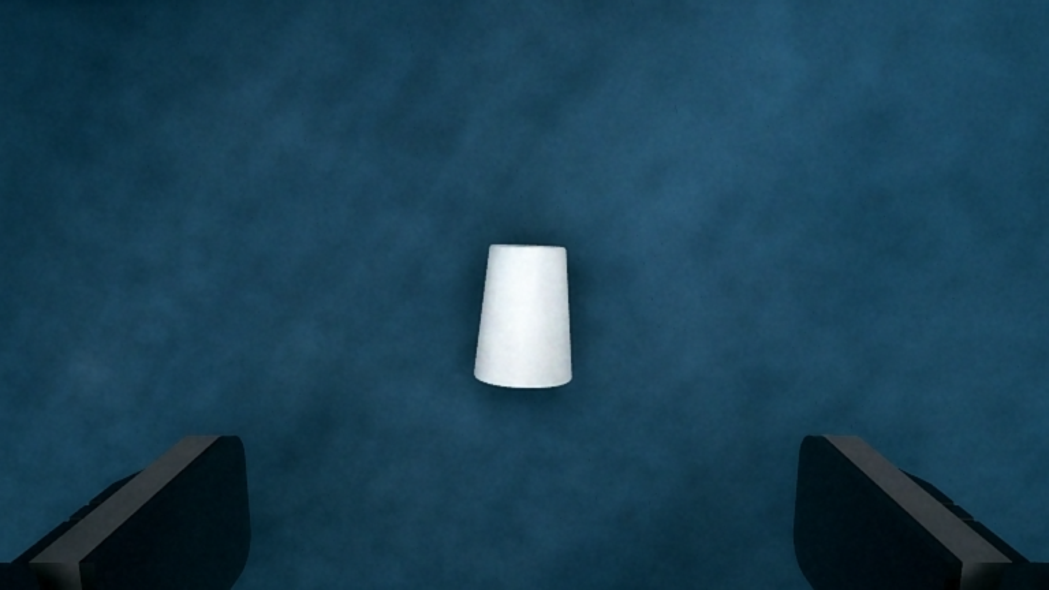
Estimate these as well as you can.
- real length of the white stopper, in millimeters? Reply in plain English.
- It's 27 millimetres long.
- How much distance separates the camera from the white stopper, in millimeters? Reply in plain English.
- Somewhere near 134 millimetres.
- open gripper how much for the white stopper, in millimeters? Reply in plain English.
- 18 millimetres or so.
